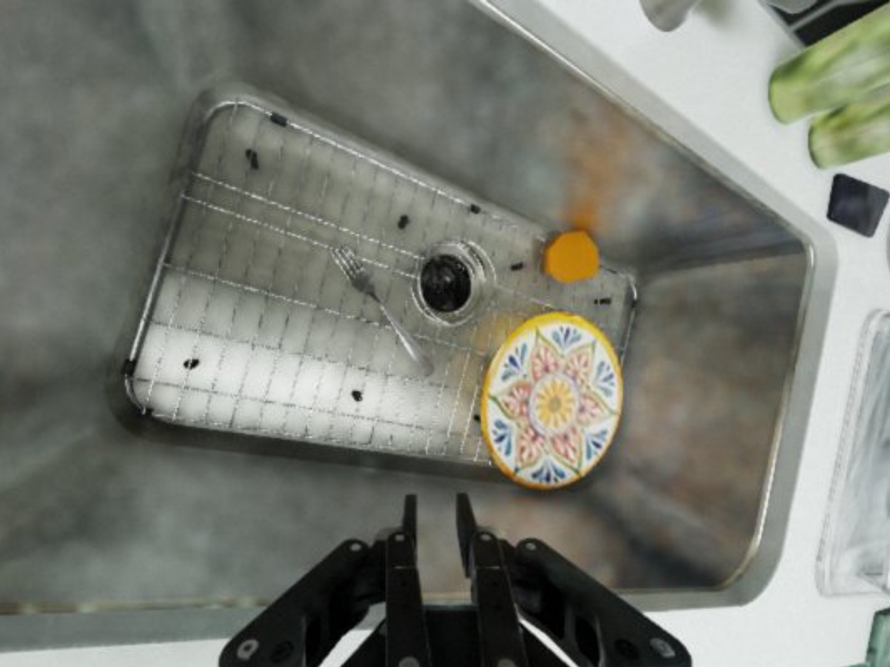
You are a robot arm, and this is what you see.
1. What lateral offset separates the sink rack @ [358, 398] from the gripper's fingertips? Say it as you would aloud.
left by nine centimetres
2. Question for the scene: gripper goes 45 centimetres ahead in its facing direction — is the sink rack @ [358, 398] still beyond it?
no
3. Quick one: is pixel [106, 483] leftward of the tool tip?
yes
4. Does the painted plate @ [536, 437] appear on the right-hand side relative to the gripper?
yes
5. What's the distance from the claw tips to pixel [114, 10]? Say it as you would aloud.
thirty-nine centimetres
